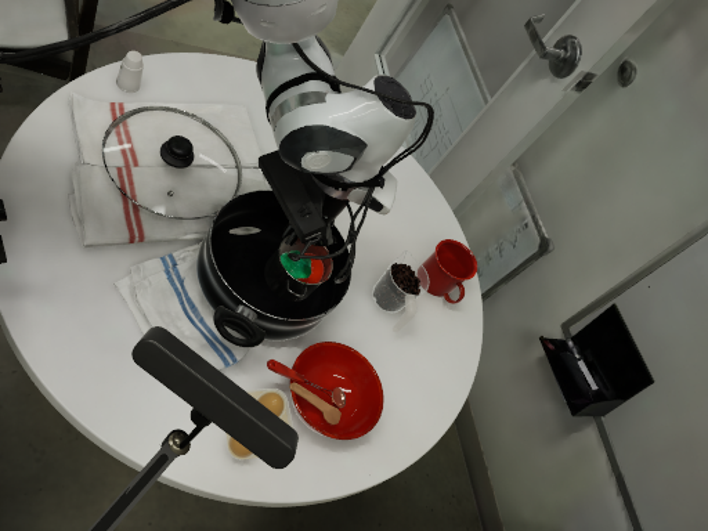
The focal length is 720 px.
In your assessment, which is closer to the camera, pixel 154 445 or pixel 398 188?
pixel 154 445

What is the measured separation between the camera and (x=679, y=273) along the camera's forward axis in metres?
1.49

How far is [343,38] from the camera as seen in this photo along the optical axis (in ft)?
9.40

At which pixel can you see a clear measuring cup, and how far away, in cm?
[380, 293], 129.4 cm

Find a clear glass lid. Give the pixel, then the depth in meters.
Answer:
(162, 161), 1.225 meters

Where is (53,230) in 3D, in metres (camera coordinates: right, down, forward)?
(-0.465, -0.055, 1.111)

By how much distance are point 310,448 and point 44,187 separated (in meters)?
0.59

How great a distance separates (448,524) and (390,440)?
2.933ft

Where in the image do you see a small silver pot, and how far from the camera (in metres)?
(288,286), 1.098 metres

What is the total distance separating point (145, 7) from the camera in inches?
96.65

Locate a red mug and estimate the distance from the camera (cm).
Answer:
(458,268), 141.3 cm

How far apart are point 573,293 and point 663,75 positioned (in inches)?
21.25

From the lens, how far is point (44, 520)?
1.53m

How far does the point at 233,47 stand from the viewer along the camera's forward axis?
254.7 centimetres

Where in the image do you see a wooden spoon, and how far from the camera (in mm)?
(328, 412), 1139 mm

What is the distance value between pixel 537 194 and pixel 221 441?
1.17m

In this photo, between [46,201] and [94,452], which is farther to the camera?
[94,452]

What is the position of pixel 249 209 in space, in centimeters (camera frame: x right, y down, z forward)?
(-17.8, -9.5, 122.3)

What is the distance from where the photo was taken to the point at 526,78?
1685 mm

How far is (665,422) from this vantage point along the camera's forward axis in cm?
149.3

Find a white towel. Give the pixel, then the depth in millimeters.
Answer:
(91, 221), 1134 millimeters

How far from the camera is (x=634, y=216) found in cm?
161.8

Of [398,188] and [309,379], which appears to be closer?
[309,379]
